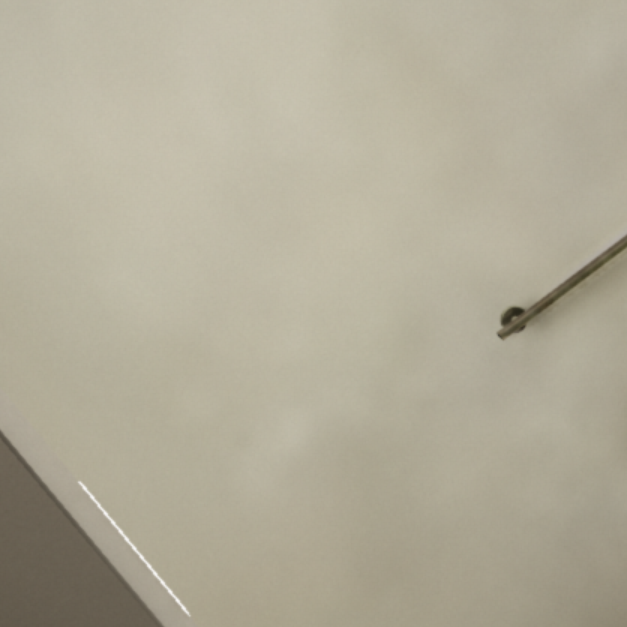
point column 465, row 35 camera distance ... 329 cm
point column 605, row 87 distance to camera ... 335 cm
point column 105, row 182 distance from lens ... 322 cm
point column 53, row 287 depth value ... 324 cm
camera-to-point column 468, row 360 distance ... 340 cm
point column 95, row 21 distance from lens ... 317 cm
